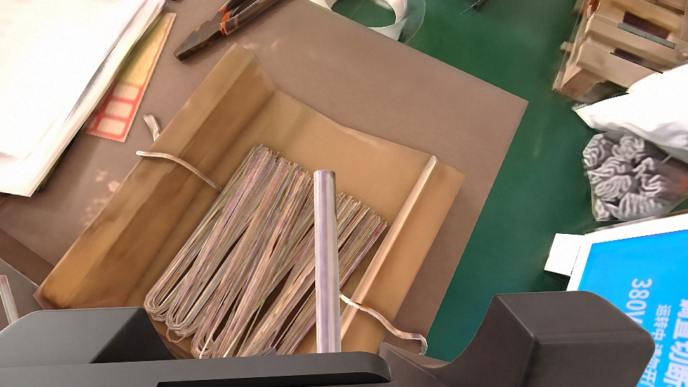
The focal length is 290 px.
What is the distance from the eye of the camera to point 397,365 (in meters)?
0.113

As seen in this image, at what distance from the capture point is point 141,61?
374 millimetres

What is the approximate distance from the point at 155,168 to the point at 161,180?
1.2 centimetres

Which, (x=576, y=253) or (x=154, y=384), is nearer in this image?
(x=154, y=384)

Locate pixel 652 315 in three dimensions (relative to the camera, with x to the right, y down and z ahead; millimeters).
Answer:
(643, 253, 620)

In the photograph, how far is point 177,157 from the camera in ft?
0.875

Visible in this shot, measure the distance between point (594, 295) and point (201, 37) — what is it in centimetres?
45.3

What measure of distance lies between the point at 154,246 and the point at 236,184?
0.331ft

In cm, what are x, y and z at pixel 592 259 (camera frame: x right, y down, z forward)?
(71.2, 18.9, 85.0)

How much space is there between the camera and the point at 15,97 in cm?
33.7

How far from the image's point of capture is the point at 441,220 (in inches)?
10.11

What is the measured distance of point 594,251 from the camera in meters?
0.860

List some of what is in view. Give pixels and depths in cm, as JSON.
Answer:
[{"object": "pliers", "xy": [211, 31], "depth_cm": 37.8}]

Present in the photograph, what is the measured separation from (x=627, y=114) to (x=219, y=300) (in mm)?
1276

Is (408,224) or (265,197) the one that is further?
(265,197)

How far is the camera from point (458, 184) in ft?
0.869

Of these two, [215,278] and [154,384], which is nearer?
[154,384]

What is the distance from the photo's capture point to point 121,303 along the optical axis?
11.09 inches
